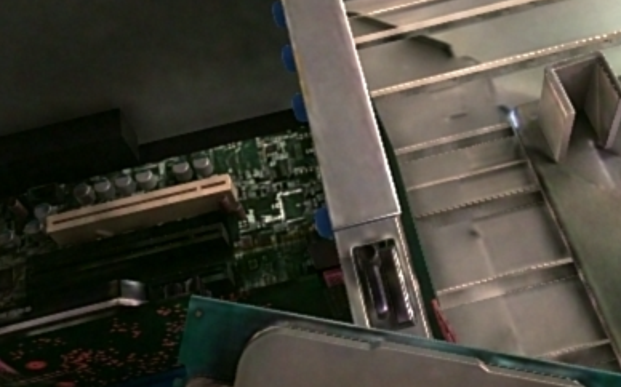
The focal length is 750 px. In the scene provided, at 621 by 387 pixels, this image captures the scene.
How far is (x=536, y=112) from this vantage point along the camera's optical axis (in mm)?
371

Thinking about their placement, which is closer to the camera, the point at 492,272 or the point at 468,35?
the point at 492,272

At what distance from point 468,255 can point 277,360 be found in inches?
10.95

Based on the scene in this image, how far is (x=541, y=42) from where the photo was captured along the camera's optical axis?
0.400 meters

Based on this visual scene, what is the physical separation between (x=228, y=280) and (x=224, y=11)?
0.116 meters

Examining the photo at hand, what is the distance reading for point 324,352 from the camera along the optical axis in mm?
79

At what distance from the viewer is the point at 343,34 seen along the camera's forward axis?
199mm

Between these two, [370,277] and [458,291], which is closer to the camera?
[370,277]

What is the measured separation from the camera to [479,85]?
393 mm

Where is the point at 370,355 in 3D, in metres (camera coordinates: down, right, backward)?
(0.017, 0.006, -0.078)

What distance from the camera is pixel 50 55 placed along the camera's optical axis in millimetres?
330

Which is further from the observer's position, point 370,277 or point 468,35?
point 468,35

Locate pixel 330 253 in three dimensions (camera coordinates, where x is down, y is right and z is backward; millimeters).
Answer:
(21, 7, -258)

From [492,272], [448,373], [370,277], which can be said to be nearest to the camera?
[448,373]

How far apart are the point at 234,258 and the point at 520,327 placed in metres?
0.131

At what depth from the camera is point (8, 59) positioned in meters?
0.328

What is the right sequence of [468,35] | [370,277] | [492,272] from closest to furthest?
[370,277], [492,272], [468,35]

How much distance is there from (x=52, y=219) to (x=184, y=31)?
106 millimetres

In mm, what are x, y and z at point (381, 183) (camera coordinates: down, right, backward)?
(-2, 17, -175)

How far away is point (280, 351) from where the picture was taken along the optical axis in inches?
3.12

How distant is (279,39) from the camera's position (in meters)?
0.345

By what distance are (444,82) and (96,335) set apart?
0.230 m

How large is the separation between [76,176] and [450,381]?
32.9 centimetres
